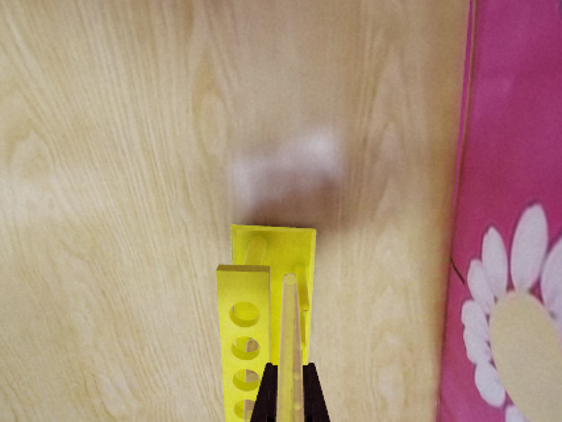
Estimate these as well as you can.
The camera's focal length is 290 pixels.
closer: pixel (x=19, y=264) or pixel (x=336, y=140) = Pixel (x=336, y=140).
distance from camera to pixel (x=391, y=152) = 26.6 cm.
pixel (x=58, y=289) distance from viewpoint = 32.3 cm.
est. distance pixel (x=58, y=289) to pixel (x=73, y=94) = 20.4 cm.
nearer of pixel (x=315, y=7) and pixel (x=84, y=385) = Pixel (x=315, y=7).
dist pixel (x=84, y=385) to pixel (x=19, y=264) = 16.7 cm.
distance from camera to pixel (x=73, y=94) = 26.3 cm.
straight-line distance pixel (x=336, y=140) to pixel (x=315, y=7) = 10.7 cm.
